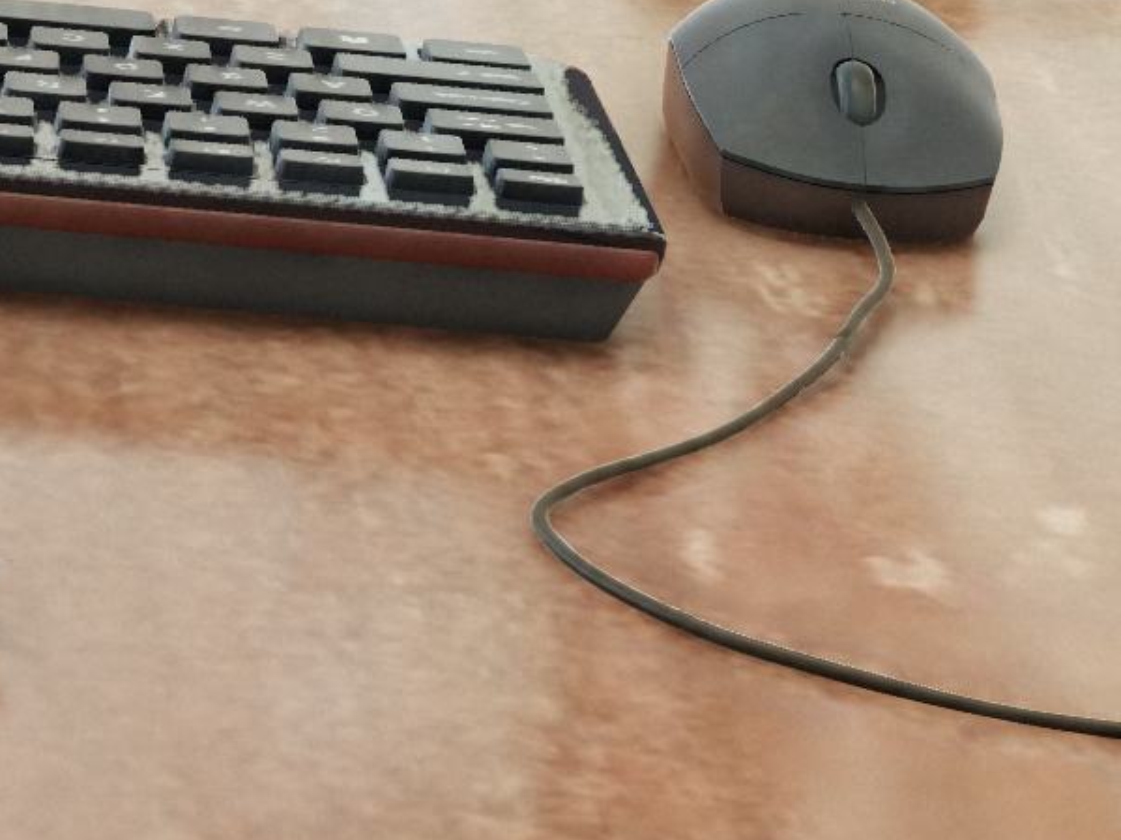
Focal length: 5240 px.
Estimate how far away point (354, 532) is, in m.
0.821
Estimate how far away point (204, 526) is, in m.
0.817
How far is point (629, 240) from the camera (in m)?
0.893
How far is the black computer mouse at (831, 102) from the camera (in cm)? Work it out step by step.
Actual span: about 6.6 cm
Edge pixels: (662, 83), (1000, 122)
Span in pixels = sqrt((1000 - 662)^2 + (122 - 83)^2) = 340 px
Distance = focal length * actual span / span in pixels = 5240 * 6.6 / 340 = 101.7 cm
